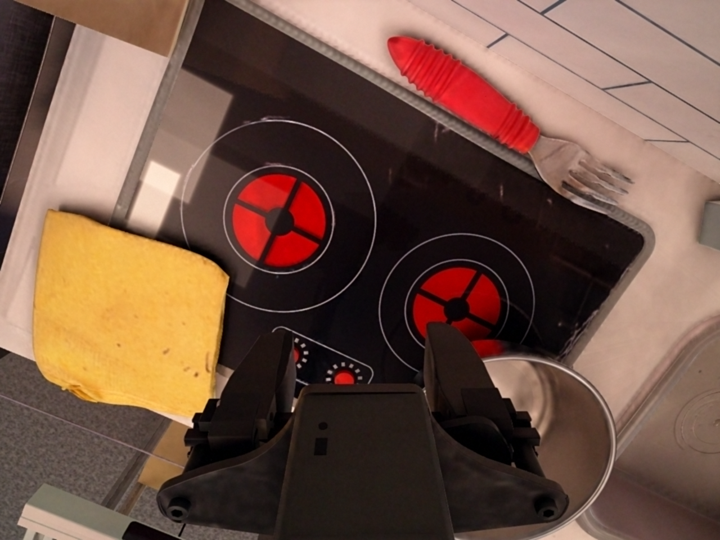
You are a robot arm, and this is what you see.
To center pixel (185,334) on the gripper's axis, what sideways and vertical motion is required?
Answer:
10.1 cm left and 4.4 cm down
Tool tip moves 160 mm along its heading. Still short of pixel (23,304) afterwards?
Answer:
No
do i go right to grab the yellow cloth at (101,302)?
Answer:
No
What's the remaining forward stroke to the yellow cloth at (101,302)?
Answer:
8.3 cm
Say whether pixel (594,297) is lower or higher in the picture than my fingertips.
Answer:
Higher
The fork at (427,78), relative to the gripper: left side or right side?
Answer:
Right
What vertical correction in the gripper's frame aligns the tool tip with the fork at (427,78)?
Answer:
9.2 cm up
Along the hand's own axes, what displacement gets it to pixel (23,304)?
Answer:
19.9 cm left, 3.2 cm down and 9.8 cm forward
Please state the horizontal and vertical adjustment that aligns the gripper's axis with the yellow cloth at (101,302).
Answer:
14.4 cm left and 2.3 cm down
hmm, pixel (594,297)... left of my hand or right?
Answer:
Right
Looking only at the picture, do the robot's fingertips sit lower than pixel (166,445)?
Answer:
No
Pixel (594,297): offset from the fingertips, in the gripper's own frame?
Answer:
13.6 cm right, 2.6 cm down and 9.5 cm forward
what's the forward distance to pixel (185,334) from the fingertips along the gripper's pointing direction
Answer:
8.3 cm
